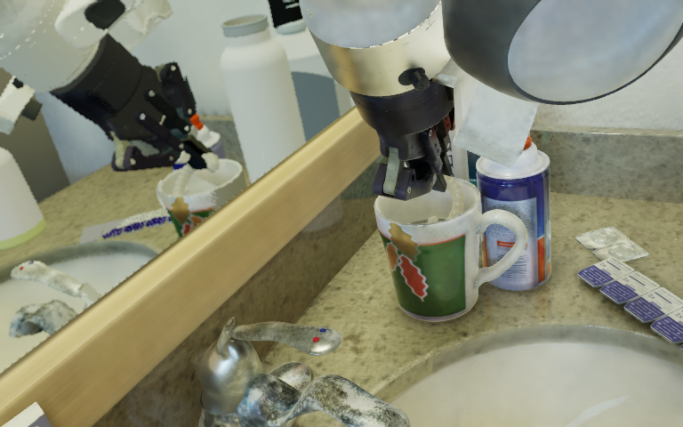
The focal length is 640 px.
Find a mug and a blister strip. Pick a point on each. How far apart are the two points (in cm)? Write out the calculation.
Mug: at (431, 290), depth ≈ 55.4 cm
Blister strip: at (658, 310), depth ≈ 52.8 cm
Offset across the image ≈ 18.5 cm
Depth offset = 55.4 − 52.8 = 2.6 cm
Straight-line distance = √(offset across the image² + depth offset²) = √(18.5² + 2.6²) = 18.7 cm
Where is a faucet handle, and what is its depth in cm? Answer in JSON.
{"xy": [221, 361], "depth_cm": 43.9}
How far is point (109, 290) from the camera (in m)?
0.437
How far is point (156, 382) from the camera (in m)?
0.461
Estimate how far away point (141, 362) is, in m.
0.448
